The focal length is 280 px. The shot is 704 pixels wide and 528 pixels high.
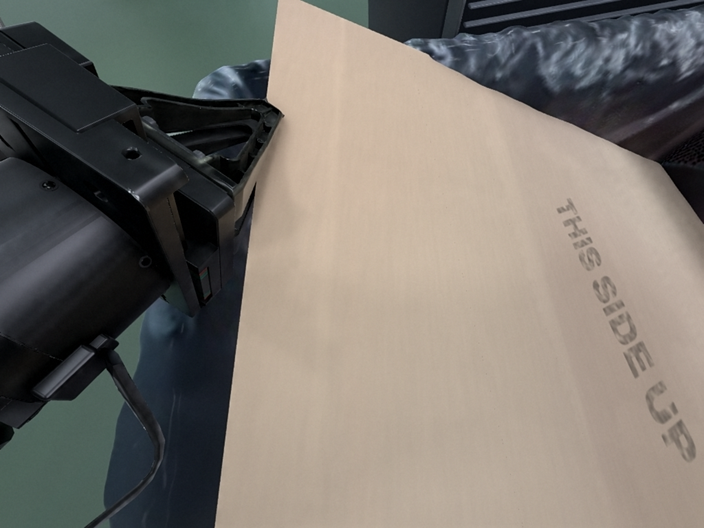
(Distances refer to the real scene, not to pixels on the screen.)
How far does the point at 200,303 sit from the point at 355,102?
0.155 meters

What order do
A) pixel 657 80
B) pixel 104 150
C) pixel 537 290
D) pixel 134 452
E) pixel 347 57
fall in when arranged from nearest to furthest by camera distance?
pixel 104 150, pixel 134 452, pixel 537 290, pixel 347 57, pixel 657 80

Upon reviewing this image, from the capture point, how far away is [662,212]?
0.319 meters

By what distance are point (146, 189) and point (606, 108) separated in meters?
0.442

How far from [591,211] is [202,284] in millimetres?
312

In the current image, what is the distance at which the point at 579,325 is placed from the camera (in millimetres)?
173

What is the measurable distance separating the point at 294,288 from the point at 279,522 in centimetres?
7.4

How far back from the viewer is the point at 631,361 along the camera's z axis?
17.8 cm

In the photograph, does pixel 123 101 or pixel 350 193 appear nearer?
pixel 123 101

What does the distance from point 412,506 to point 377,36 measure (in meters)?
0.308

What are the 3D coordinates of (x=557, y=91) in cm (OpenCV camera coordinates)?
(21.0, -17.6, 28.4)

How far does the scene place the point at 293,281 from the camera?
0.116m

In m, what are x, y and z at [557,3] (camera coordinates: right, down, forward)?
(0.215, -0.272, 0.292)

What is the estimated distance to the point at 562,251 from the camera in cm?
20.2

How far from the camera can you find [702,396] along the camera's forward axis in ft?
0.631

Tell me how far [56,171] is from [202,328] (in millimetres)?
121

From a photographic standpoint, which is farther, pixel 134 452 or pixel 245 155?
pixel 134 452

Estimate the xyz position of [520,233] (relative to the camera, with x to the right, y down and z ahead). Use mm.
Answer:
(115, -21, 191)

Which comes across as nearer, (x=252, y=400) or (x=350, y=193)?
(x=252, y=400)

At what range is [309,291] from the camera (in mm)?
116

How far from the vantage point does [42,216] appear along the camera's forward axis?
7.0 centimetres

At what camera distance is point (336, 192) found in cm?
14.5

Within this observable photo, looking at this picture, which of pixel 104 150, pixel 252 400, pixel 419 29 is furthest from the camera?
pixel 419 29
